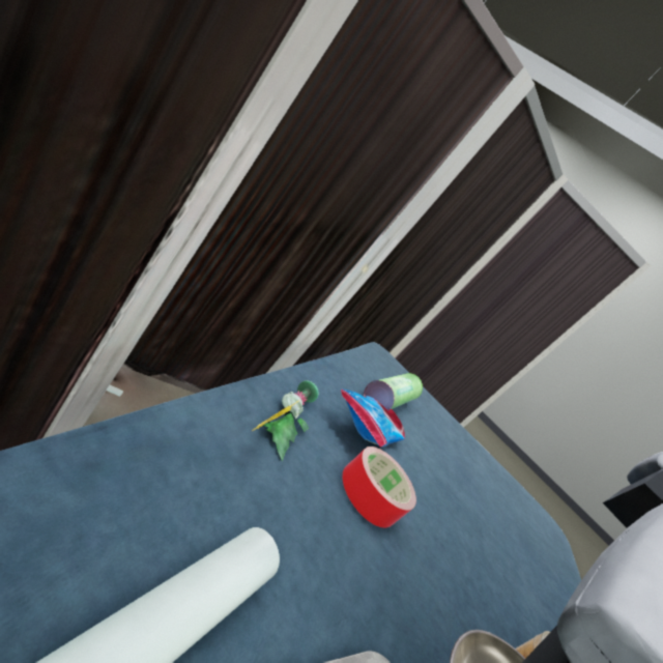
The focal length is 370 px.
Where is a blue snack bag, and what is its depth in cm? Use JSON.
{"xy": [362, 410], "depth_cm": 59.5}
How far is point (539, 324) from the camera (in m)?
1.52
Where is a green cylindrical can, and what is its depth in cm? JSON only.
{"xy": [397, 388], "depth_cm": 76.1}
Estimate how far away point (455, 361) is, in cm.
159.7
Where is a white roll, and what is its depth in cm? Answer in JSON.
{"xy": [199, 608], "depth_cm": 24.9}
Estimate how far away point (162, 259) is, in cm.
45.9
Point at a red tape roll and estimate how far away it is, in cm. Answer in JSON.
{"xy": [377, 513], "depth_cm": 48.9}
